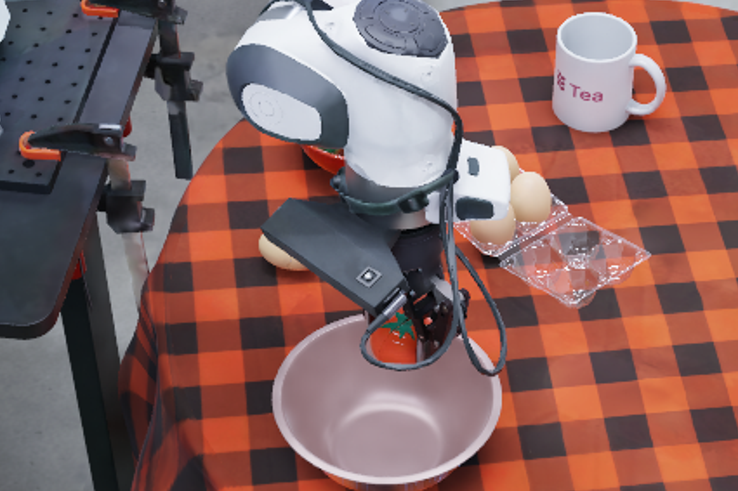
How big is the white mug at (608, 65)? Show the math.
True size ≈ 12.1 cm
Endpoints: (608, 13), (608, 130)
Apparent size = 130 - 13 = 117 px
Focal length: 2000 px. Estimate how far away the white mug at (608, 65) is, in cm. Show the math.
Distance = focal length · true size / apparent size = 2000 · 12.1 / 117 = 206.8 cm
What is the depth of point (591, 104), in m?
2.079
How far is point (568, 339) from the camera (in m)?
1.909
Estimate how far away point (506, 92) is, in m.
2.147
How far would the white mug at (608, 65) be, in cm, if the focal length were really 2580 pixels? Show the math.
Distance = focal length · true size / apparent size = 2580 · 12.1 / 117 = 266.8 cm
